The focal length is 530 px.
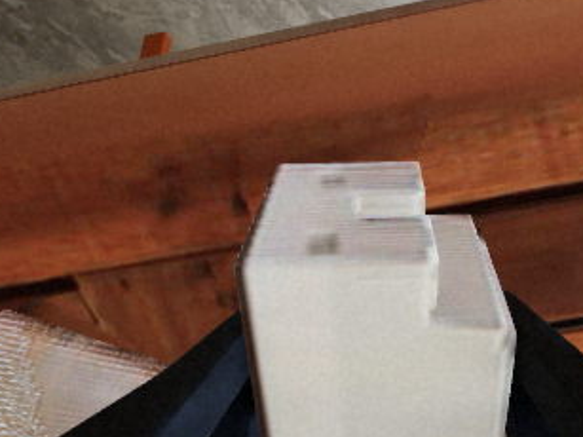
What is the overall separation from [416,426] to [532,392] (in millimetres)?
27

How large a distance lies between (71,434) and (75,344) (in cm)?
12.6

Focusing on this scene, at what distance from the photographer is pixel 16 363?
18.2 centimetres

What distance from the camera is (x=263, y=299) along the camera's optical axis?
0.094 metres

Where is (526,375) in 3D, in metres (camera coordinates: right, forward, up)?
(0.040, 0.087, -0.026)

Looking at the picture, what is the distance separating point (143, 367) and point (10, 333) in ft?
0.130

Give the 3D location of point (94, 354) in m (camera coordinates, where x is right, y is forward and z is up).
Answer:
(-0.057, 0.192, -0.040)

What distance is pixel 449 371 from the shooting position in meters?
0.096

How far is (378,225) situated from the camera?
0.309 feet

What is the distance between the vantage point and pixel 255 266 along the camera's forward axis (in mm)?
90

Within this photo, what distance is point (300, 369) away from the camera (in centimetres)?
10.1

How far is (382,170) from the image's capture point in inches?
4.34

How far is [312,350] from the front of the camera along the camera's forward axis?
98 mm
